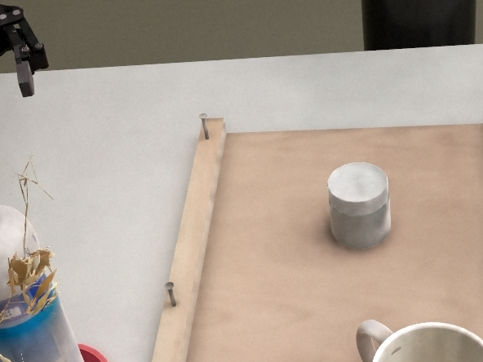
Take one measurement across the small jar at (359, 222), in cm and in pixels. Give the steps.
Actual size ≈ 5.0 cm
Endpoints: (331, 226), (390, 218)
Size in pixels = √((390 − 331)² + (226 − 218)²) = 60 px
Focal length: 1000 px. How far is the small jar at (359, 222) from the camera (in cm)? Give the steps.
Distance = focal length × actual size ÷ size in pixels = 1000 × 5.0 ÷ 60 = 83.3 cm
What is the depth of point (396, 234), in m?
0.85
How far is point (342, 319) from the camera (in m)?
0.78
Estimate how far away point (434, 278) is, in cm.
80.3
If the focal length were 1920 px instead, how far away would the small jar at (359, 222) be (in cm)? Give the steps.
Distance = focal length × actual size ÷ size in pixels = 1920 × 5.0 ÷ 60 = 160.0 cm
